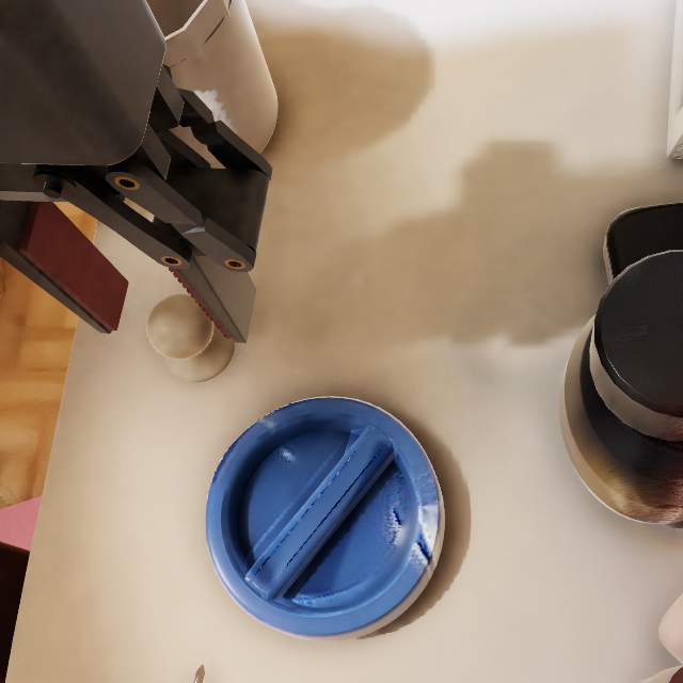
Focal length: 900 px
Input: Find the real distance, not the image one, between the surface at (x=115, y=53) and the surface at (x=668, y=421).
[A] 162 mm
[B] 493 mm
[C] 93 mm
[D] 283 mm
Output: A
Input: need distance the surface at (x=663, y=515) to the surface at (x=179, y=317)
[A] 183 mm
[B] 289 mm
[C] 457 mm
Output: A
Input: Taking 2000 mm as the threshold, is the surface at (x=13, y=434) beyond it from the camera?
[A] No
[B] Yes
Output: A
Input: Find the distance between the surface at (x=179, y=317) and the camera.
[A] 108 mm
[B] 341 mm
[C] 605 mm
[D] 192 mm
Output: B
Input: What is the distance between the surface at (x=113, y=123) and the surface at (x=13, y=434), measured point to point?
[A] 545 mm
[B] 868 mm
[C] 342 mm
[D] 1382 mm
Output: D
